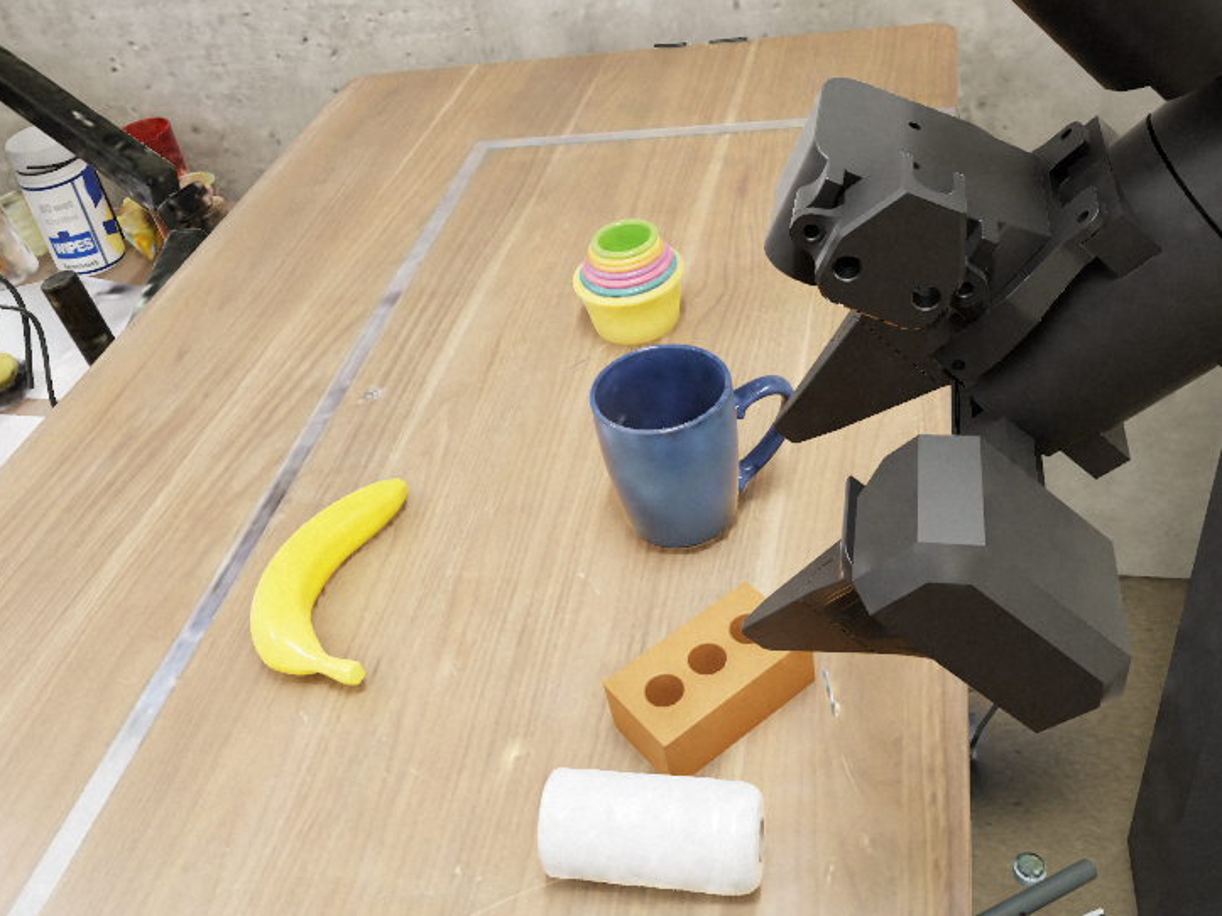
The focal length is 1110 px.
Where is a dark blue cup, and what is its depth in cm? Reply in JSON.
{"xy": [673, 386], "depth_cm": 68.6}
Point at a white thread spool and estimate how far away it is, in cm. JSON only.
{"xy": [678, 837], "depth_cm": 48.8}
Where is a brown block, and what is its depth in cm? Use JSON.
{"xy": [712, 671], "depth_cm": 59.1}
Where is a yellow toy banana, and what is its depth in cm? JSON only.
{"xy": [349, 526], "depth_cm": 71.9}
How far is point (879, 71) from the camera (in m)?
1.142
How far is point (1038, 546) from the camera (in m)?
0.231
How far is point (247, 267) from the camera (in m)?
1.070
